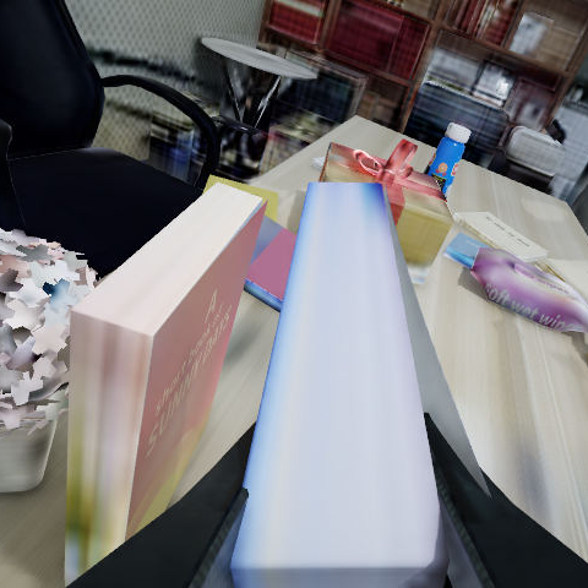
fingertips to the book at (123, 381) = 11.9 centimetres.
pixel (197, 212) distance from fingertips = 18.8 centimetres.
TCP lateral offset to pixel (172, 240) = Left: 8.2 centimetres.
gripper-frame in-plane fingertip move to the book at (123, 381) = Left: 8.6 centimetres and down: 4.0 centimetres.
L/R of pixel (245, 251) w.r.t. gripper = Left.
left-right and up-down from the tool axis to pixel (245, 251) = Left: 6.2 centimetres and down: 3.7 centimetres.
